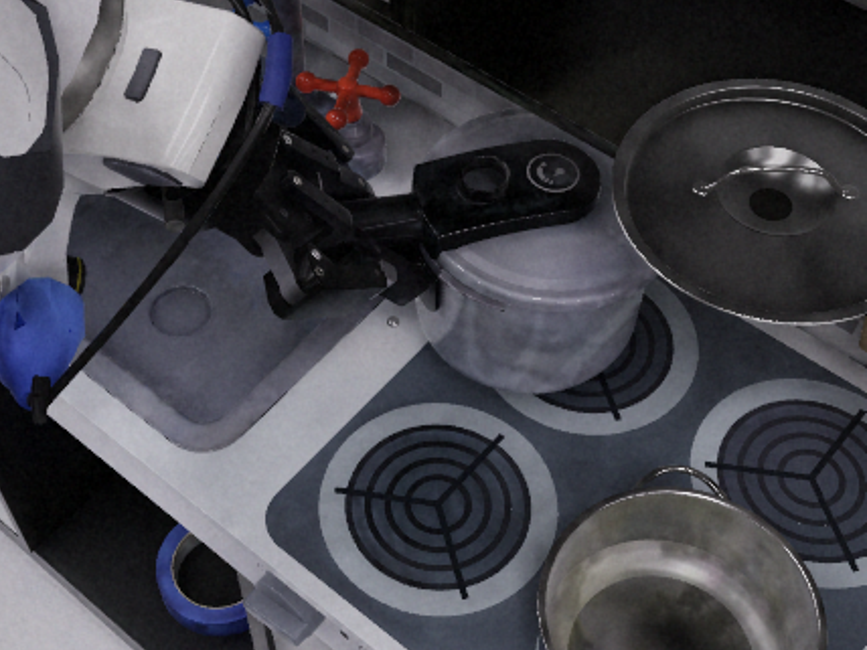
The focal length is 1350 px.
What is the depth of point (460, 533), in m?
0.66
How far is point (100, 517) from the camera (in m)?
1.17
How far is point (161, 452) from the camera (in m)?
0.69
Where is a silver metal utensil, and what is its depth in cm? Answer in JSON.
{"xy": [687, 195], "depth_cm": 50.3}
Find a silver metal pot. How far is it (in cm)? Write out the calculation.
Position in the image: (606, 604)
Opposite edges: (538, 581), (813, 581)
Span in pixels = 813 - 538 = 275 px
Actual span ≈ 11.8 cm
Distance = focal length × actual span / span in pixels = 1350 × 11.8 / 275 = 57.9 cm
